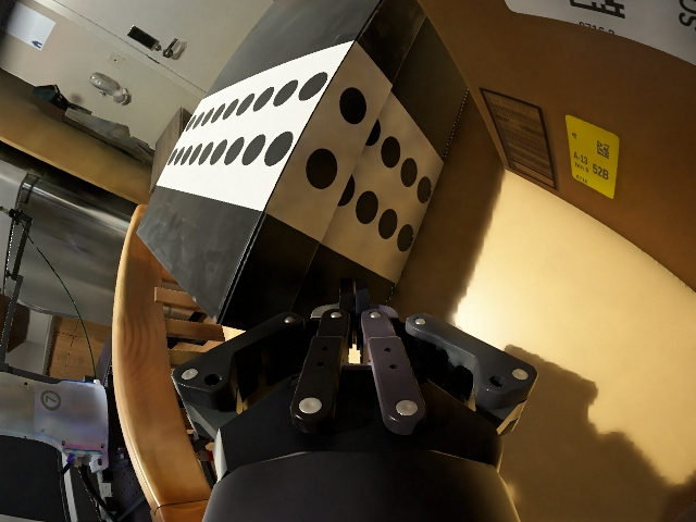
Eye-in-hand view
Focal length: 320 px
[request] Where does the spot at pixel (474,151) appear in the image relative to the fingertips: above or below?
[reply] above
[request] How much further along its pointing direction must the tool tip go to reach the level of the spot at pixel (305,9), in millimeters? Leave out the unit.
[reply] 115
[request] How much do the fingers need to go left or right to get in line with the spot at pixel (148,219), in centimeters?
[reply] 18.9 left
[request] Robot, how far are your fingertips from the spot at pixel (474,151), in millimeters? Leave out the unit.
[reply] 146
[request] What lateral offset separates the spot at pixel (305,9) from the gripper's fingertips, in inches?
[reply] 1.5 left
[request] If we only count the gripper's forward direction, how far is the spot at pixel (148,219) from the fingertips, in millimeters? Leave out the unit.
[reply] 95
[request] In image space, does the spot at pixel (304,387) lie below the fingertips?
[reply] yes
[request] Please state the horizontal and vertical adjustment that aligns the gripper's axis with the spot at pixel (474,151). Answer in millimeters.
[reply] 94 right, 80 up
